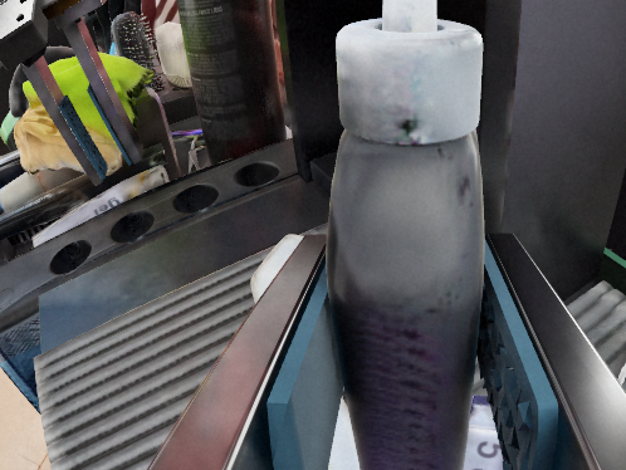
Q: Could you estimate how far the small black applicator bottle seen at x=402, y=314 is from the camera (millimeters)? Answer in a sentence.
A: The camera is 61 mm from the small black applicator bottle seen at x=402, y=314.
Q: Depth reading at the tall black pump bottle seen at x=216, y=53 (millimeters)? Answer in a sentence.
A: I'd estimate 389 mm.
Q: How far is the surface at x=43, y=396 from me, looking through this camera (millimeters)? Answer in a sentence.
A: It's 241 mm away.
